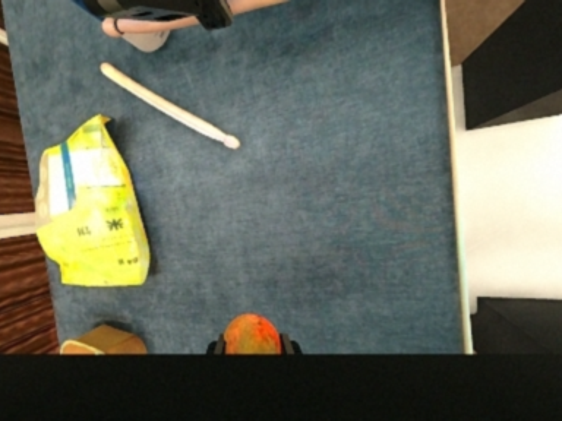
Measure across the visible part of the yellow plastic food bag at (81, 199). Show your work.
Real size ≈ 22.3 cm
Endpoints: (66, 140), (105, 286)
Apparent size = √((105 - 66)² + (286 - 140)²) = 151 px
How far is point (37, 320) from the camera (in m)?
0.602
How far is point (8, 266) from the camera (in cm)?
55.4
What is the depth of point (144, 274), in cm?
30.3
